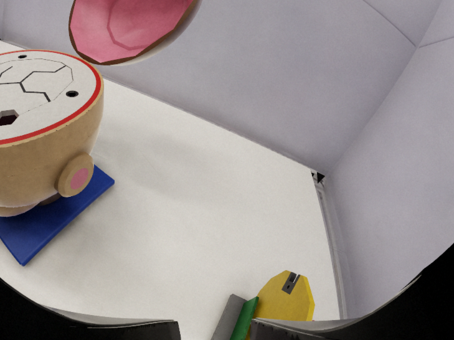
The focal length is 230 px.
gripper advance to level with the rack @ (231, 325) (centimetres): 11.8
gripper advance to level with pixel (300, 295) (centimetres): 7.4
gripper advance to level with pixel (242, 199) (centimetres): 30.2
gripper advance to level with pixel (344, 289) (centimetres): 22.6
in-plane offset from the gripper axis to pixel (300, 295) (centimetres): right by 6.4, down by 5.4
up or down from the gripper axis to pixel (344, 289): down
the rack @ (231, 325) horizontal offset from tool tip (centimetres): right by 1.1
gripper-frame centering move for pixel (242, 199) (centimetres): right by 3.3, down by 3.2
